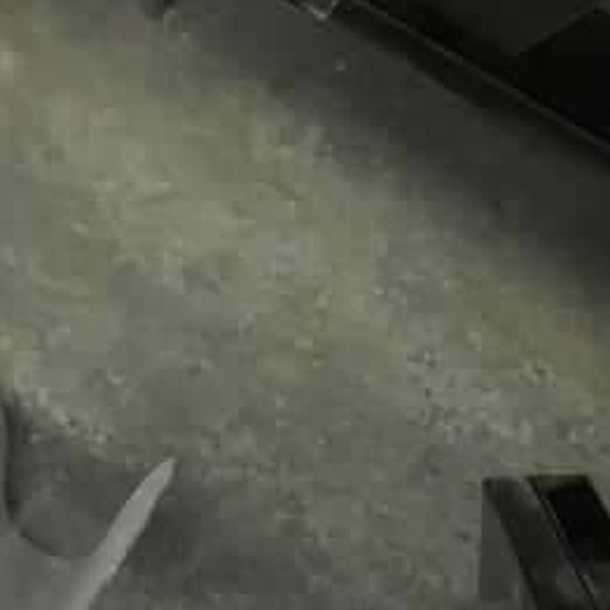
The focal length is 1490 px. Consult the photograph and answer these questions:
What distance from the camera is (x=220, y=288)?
1069mm

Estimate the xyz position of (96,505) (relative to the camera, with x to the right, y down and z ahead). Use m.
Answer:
(-0.150, 0.145, 1.072)

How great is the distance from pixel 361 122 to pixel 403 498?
0.272 metres

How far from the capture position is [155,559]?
107.6 centimetres

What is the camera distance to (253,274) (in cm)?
107.0

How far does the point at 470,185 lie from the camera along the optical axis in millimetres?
1074

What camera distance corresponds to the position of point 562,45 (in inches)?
38.28

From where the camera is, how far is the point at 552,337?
108.2cm

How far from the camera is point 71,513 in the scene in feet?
3.516

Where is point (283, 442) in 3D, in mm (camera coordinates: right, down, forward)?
(-15, 99, 1076)

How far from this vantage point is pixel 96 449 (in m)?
1.071

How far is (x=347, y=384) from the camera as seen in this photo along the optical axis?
42.38 inches

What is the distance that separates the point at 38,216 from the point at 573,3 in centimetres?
45.0

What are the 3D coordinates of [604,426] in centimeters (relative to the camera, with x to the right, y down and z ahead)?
(21.4, 8.7, 108.6)

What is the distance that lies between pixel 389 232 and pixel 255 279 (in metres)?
0.101
